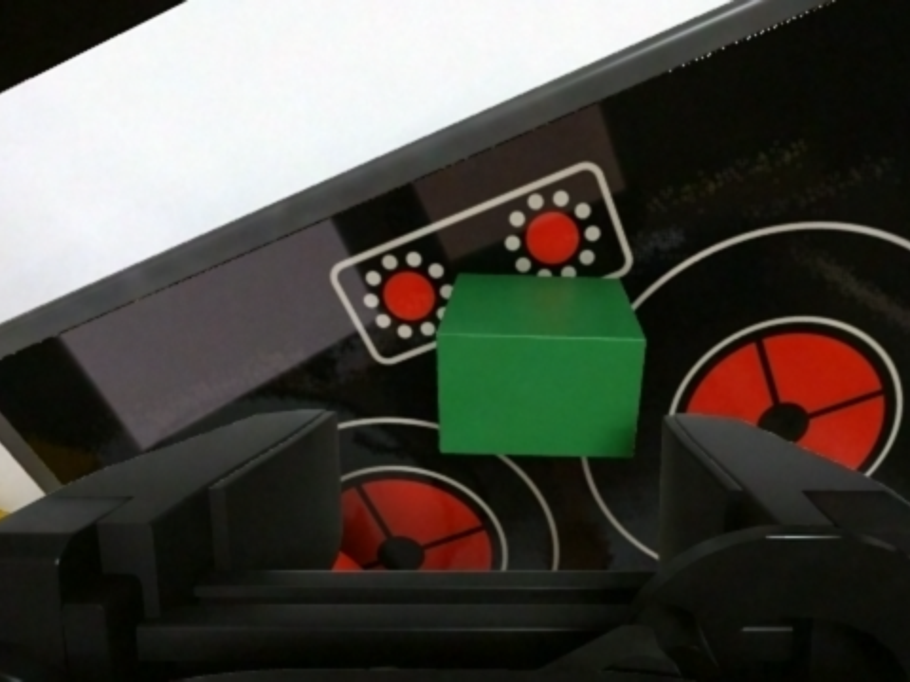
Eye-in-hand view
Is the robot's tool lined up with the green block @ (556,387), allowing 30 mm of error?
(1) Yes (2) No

1

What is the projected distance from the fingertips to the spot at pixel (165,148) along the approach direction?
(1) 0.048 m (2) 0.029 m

1

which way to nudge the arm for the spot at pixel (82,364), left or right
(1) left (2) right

1

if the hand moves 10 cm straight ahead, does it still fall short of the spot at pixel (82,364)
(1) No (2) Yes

1

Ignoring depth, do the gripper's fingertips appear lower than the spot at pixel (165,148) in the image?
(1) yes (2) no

1

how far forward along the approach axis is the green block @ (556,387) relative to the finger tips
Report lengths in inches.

0.7 in

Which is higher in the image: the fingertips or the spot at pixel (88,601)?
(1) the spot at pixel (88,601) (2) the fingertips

2

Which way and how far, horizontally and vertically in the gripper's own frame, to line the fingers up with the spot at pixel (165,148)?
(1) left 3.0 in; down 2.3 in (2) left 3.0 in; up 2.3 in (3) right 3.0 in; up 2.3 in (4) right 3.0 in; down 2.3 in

2

